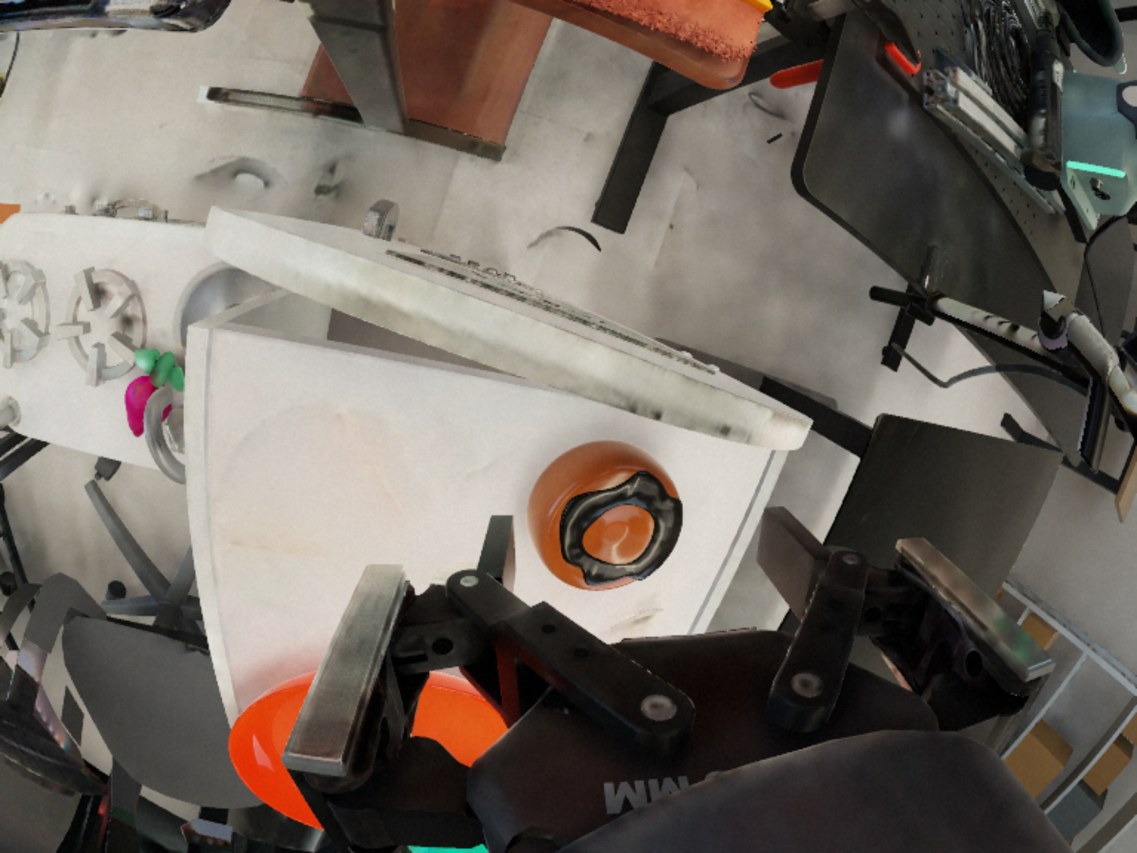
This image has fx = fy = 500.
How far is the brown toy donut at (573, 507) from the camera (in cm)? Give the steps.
True size: about 5.7 cm
Edges: (531, 542), (676, 487)
Apparent size = sqrt((676 - 531)^2 + (542 - 487)^2) = 155 px
Distance from the camera = focal length * true size / apparent size = 500 * 5.7 / 155 = 18.4 cm
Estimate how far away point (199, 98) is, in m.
0.600
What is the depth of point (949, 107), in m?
0.266
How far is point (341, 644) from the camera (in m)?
0.079
